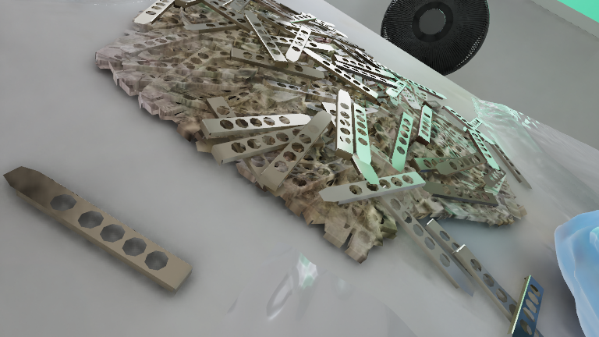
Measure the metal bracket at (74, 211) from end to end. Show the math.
True size: about 12.0 cm
Edges: (10, 171), (185, 281)
Size in the image = sqrt((185 - 10)^2 + (281 - 171)^2) = 207 px
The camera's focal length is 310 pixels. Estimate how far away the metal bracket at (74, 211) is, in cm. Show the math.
Depth = focal length * true size / size in the image = 310 * 12.0 / 207 = 18.0 cm
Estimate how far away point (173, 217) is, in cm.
21.0
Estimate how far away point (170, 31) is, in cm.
37.0
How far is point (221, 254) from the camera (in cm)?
20.5
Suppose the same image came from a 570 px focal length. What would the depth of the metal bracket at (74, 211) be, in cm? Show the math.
Depth = focal length * true size / size in the image = 570 * 12.0 / 207 = 33.0 cm
